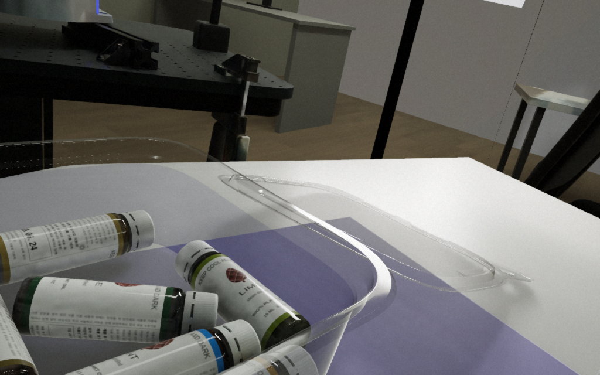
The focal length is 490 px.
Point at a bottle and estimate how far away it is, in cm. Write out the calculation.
Pixel: (160, 323)
Edge pixels: (13, 304), (182, 316)
Size in pixels = √((182 - 13)² + (316 - 304)²) = 169 px
Actual size ≈ 6.4 cm
Depth = focal length × actual size / size in pixels = 490 × 6.4 / 169 = 18.6 cm
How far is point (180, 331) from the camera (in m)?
0.202
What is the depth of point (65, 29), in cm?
72.7
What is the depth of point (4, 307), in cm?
18.5
